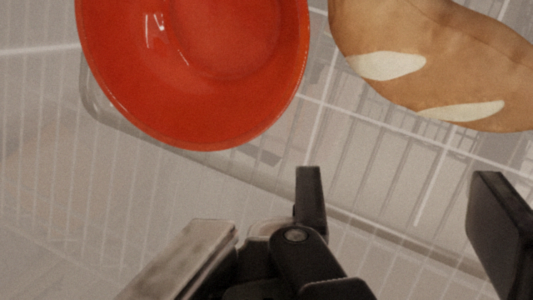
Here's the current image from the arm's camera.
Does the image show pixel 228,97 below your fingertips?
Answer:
no
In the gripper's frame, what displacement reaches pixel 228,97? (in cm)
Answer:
left by 7.3 centimetres; down by 3.9 centimetres; forward by 21.9 centimetres
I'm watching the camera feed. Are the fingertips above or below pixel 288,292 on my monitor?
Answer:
above
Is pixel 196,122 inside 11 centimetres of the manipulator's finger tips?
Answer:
no
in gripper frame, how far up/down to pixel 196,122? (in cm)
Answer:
down by 5.3 centimetres
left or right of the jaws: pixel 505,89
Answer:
right
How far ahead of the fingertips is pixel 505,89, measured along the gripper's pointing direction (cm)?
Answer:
12.8 centimetres
